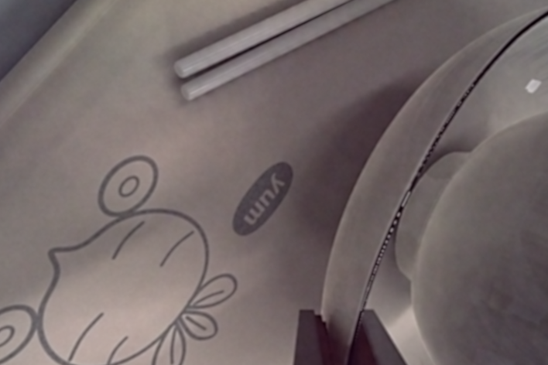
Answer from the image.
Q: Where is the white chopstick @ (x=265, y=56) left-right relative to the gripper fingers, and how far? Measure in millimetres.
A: left by 20
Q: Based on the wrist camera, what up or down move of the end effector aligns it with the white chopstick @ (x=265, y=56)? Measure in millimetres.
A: up by 82
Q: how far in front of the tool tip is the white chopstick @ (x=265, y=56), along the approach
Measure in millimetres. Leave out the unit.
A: 18
